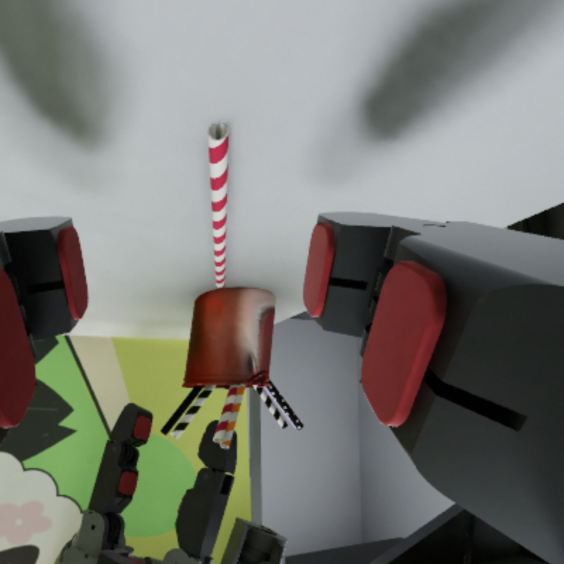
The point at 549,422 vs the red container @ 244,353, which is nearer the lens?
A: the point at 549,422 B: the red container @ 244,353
A
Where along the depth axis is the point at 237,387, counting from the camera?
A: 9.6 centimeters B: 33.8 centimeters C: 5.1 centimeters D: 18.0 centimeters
B
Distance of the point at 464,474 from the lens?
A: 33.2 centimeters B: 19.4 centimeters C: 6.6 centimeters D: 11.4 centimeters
C
